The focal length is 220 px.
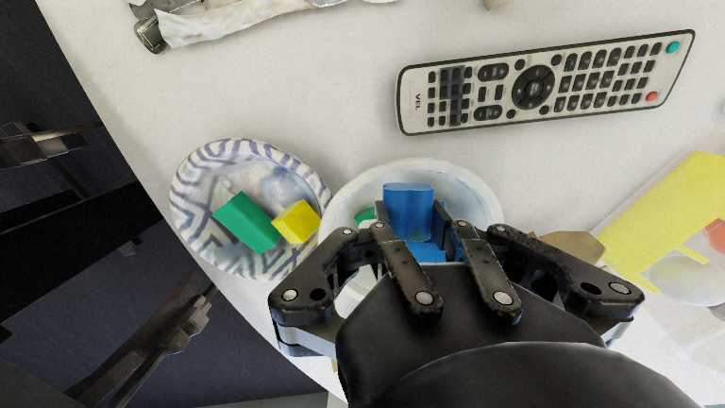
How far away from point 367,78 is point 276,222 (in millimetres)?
151

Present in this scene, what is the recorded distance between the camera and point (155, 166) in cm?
22.0

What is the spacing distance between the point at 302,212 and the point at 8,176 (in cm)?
175.1

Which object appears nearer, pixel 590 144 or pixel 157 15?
pixel 157 15

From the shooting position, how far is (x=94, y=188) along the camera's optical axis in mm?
1038

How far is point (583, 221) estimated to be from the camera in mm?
246

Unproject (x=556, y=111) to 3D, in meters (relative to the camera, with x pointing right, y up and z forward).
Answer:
(0.152, 0.072, 0.174)

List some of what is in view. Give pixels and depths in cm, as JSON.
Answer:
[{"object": "green bar", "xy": [261, 230], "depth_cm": 22.1}, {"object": "cream napkin", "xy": [246, 14], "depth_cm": 15.7}, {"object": "yellow cube", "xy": [296, 223], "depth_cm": 20.5}, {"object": "remote control", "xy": [530, 81], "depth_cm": 16.5}]

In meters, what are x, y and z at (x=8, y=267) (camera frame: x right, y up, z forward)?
(-0.365, -0.066, 0.229)

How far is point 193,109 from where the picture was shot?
19.6 cm

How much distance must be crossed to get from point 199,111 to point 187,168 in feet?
0.182

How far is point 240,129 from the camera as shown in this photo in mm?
204

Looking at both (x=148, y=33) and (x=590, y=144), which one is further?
(x=590, y=144)

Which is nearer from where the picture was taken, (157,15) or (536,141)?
(157,15)

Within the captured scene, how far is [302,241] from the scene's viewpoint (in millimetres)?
206

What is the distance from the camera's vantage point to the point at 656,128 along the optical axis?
202 millimetres

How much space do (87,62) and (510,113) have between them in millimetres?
342

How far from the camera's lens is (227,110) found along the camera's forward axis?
196mm
